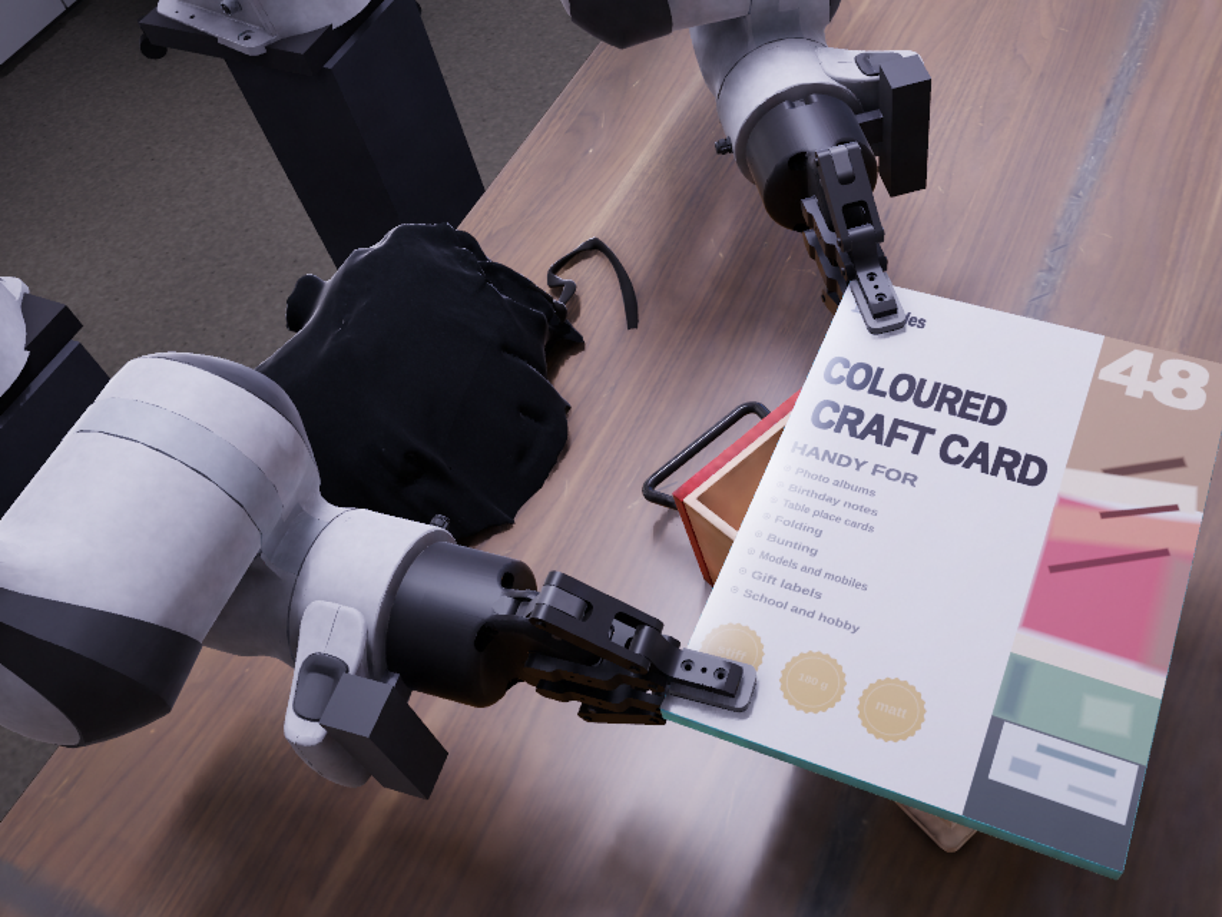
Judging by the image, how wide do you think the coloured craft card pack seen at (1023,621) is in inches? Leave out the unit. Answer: 8.4
